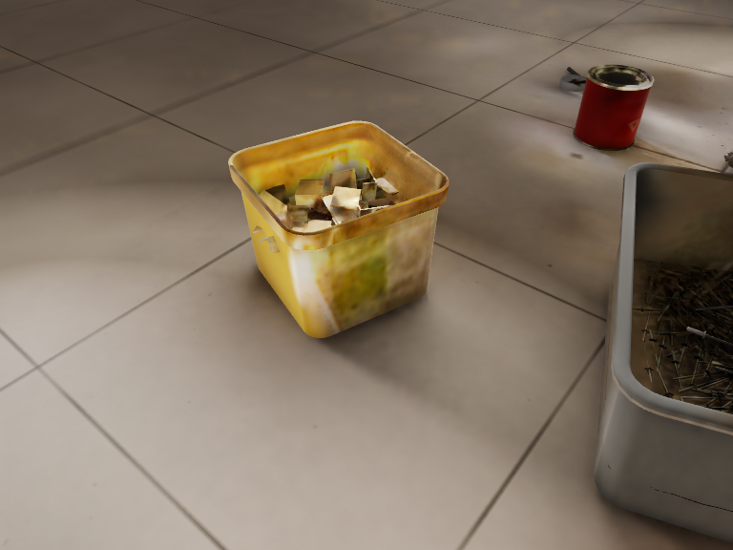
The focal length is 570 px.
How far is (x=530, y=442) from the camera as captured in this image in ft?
1.181

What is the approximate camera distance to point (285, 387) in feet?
1.294

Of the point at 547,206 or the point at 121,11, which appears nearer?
the point at 547,206

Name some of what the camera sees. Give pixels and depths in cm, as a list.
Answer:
- metal rivets (670, 361): 37.4 cm
- red can (606, 110): 63.0 cm

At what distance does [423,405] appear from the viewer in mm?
382

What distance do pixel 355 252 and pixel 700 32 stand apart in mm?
921

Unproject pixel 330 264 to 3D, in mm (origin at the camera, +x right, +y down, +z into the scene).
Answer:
(-24, -7, 387)

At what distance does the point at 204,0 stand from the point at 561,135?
82.5 centimetres

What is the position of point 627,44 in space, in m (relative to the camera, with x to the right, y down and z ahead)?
(0.429, -0.379, 0.939)

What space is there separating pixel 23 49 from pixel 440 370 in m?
0.917

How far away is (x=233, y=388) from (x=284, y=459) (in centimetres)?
7.0

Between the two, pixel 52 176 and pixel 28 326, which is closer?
pixel 28 326

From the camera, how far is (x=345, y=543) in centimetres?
31.1

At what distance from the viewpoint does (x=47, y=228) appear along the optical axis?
1.776ft

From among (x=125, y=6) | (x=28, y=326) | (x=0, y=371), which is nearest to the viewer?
(x=0, y=371)

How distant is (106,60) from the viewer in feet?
2.917

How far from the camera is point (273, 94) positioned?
2.579ft

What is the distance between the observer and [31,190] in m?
0.594
